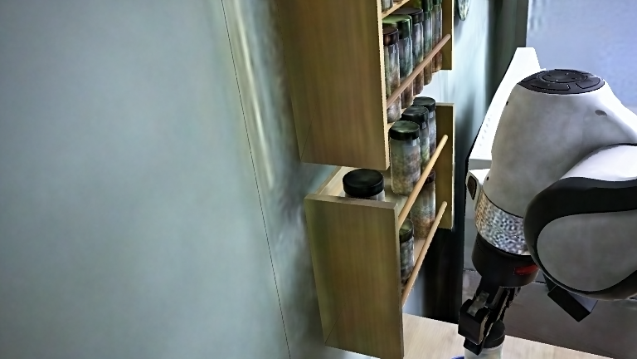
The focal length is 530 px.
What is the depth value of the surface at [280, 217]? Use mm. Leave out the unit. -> 572
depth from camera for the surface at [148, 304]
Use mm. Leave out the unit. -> 391
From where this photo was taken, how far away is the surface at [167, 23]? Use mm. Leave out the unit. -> 382
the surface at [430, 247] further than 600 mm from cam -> Yes
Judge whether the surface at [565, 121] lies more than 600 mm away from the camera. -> No
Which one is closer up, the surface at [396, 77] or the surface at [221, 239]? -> surface at [221, 239]
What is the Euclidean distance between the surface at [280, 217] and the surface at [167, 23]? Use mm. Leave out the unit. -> 254
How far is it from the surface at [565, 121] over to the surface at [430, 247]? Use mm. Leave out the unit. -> 919
